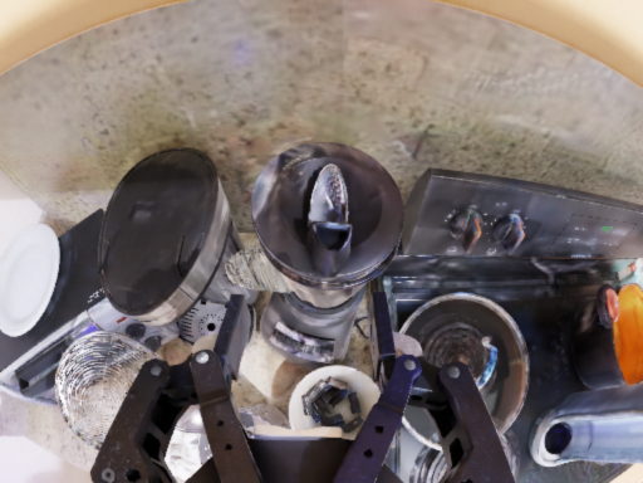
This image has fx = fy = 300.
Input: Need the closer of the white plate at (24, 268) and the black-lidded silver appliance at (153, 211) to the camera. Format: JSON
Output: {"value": "black-lidded silver appliance"}
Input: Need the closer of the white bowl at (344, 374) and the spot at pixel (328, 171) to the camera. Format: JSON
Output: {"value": "spot at pixel (328, 171)"}
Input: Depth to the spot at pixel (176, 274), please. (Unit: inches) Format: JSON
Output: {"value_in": 11.3}
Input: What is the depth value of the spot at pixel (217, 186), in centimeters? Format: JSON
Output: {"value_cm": 32.8}
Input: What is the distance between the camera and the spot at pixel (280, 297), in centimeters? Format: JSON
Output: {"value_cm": 49.4}
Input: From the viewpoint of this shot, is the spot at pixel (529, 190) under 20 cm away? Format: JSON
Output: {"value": false}
